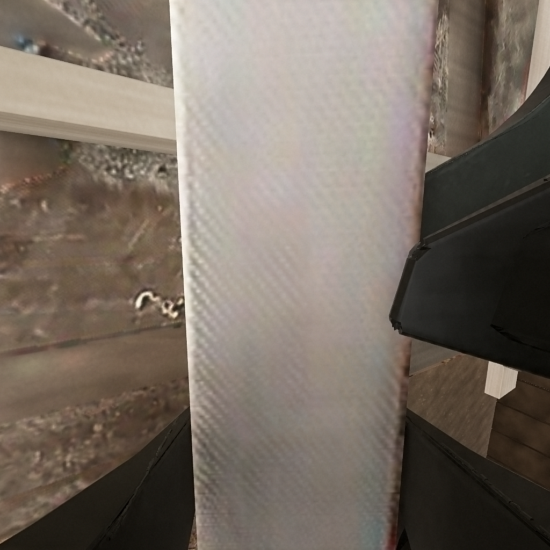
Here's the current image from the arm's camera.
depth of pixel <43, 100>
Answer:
Close to 149 millimeters.
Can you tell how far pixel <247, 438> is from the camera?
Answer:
The camera is 91 millimeters from pixel <247, 438>.
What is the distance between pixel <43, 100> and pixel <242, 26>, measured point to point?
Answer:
The distance is about 119 millimeters.
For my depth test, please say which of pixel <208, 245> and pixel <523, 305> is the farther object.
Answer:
That's pixel <208, 245>.
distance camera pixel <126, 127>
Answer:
Pixel <126, 127> sits about 169 millimeters away.
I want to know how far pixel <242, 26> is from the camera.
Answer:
72 millimeters or so.
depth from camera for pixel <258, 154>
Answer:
That's 77 millimeters.
